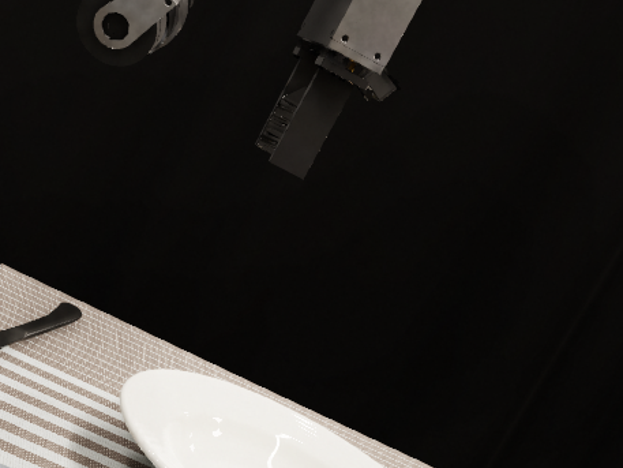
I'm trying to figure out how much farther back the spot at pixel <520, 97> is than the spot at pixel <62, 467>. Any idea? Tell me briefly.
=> 1.13m.
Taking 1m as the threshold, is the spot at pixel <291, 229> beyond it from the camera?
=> Yes
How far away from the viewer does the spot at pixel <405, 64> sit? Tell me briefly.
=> Depth: 1.65m.
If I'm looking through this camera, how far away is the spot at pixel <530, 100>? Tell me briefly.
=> Looks like 1.68m.
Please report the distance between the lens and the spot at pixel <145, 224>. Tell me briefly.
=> Maybe 1.64m.
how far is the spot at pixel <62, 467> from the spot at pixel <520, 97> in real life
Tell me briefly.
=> Close to 1.24m.
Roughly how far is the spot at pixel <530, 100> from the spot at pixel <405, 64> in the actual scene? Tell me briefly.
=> Around 0.19m.
